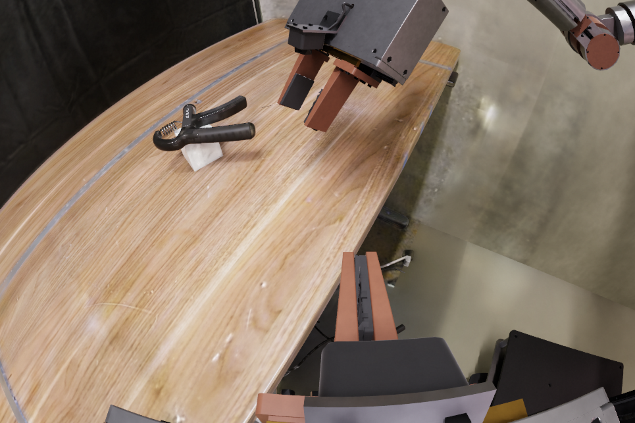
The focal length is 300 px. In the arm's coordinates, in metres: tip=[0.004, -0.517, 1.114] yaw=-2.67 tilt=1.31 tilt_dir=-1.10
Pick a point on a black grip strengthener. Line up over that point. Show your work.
Black grip strengthener: at (192, 133)
Spot straight below the gripper: (339, 400)
Gap right in the image ~ -0.205 m
Gap up in the image ~ 0.255 m
Image right, in the arm's axes = (cos(yaw), sin(yaw)) = (cos(-2.67), sin(-2.67)) = (-0.891, -0.454)
Image up, in the arm's axes = (-sin(yaw), cos(yaw)) = (0.454, -0.891)
Move = gap right * image right + gap up * image up = -0.205 * (-0.891, -0.454) + 0.255 * (0.454, -0.891) = (0.298, -0.134) m
Target = tip + move = (0.004, -0.517) + (0.298, -0.134) = (0.302, -0.651) m
Distance to move = sqrt(0.298**2 + (-0.134)**2) = 0.327 m
Lined up to begin with (within 0.02 m)? 0.327 >= 0.02, so no
